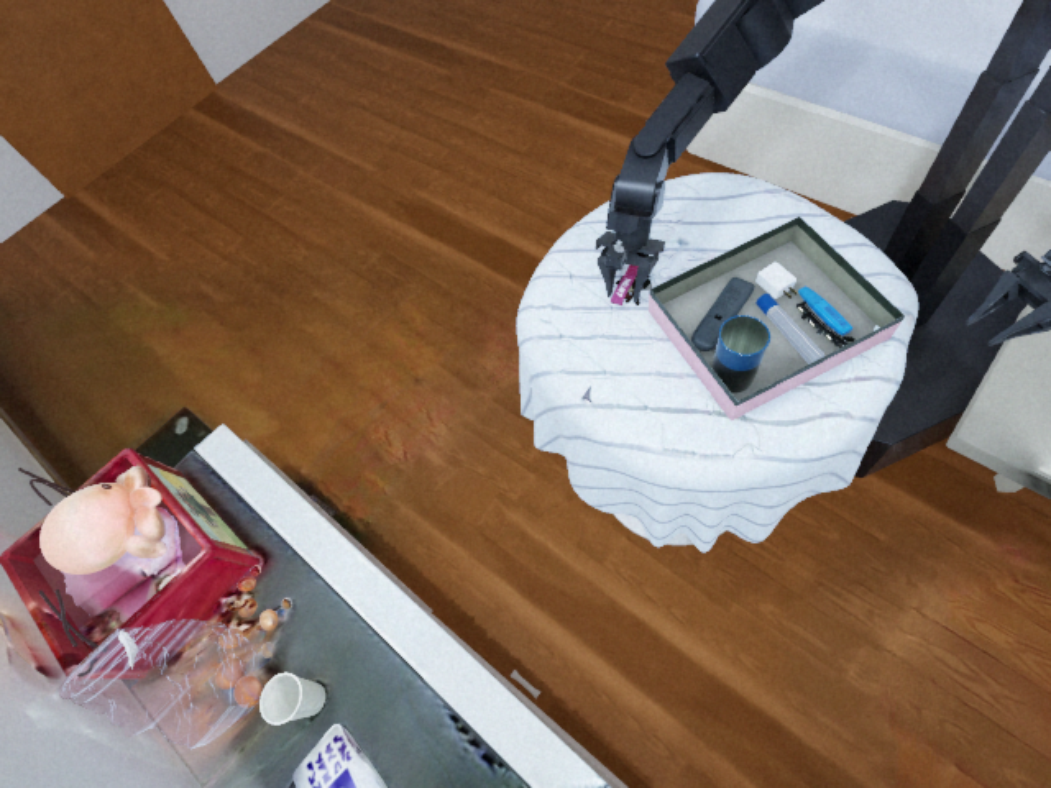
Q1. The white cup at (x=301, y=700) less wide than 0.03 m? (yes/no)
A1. no

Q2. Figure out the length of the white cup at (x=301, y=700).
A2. about 0.111 m

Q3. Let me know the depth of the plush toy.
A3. about 1.042 m

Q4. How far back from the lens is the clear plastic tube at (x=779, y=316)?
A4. about 0.954 m

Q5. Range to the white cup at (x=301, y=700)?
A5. about 1.006 m

